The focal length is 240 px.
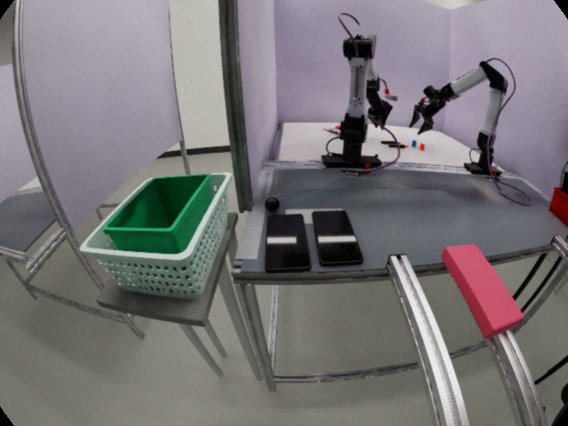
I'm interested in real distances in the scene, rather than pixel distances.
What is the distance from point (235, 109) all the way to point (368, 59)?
0.474m

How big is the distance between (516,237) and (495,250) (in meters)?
0.127

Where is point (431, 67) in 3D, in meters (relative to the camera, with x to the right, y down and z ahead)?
(0.991, -0.979, 1.159)

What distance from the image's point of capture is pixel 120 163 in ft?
2.890

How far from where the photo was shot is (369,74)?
74.5 cm

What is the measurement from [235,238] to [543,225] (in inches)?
36.07

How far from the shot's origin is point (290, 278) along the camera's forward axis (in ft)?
1.280

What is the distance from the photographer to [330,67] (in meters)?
1.244

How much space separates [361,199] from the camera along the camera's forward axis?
56.1 cm

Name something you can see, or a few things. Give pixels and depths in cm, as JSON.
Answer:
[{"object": "phone", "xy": [287, 248], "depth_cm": 40.5}, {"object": "lattice basket", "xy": [115, 272], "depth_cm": 29.5}]

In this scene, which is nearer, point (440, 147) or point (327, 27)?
point (440, 147)

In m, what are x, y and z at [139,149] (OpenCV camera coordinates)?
(-0.738, -0.325, 1.027)

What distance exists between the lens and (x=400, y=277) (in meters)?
0.306

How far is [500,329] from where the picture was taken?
7.12 inches

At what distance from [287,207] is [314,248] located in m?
0.151

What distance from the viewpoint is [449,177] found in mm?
678

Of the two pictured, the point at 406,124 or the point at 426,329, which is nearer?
the point at 426,329

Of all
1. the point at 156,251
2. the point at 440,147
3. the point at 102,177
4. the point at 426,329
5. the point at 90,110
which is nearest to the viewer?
the point at 426,329
